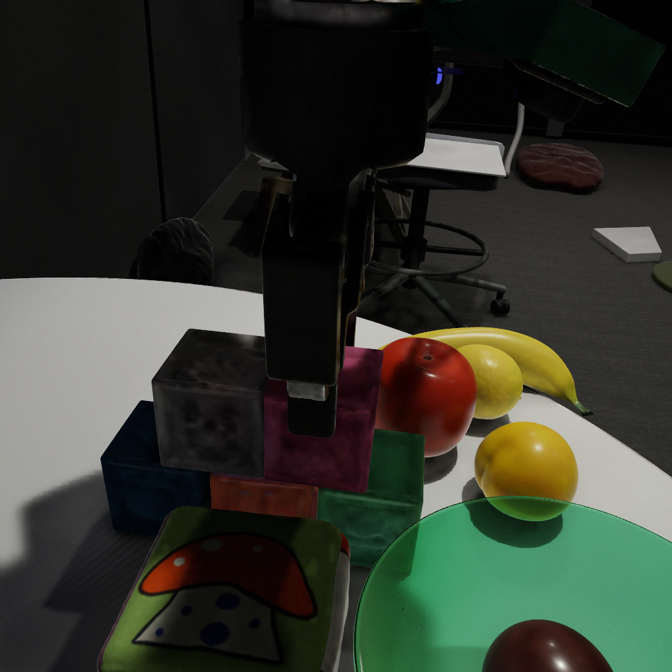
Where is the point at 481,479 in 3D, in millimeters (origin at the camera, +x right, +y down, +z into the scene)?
(87, 86, 373)

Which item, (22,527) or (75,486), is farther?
(75,486)

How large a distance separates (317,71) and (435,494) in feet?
0.890

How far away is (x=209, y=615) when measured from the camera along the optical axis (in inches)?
8.54

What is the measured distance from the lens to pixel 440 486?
1.305 feet

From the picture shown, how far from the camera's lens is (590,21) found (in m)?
0.174

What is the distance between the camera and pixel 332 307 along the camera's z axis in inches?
8.51

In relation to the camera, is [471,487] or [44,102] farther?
[44,102]

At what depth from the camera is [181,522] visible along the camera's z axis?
256 mm

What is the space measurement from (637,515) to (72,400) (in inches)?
15.47

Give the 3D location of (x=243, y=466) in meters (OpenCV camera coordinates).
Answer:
(-0.047, 0.067, 0.318)

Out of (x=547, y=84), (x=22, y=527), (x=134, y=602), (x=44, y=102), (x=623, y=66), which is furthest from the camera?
(x=44, y=102)

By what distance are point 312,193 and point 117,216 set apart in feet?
6.419

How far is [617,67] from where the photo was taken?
0.589 ft

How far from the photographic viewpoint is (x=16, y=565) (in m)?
0.329

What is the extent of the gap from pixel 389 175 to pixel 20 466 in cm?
156.2

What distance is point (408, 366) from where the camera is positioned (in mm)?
385
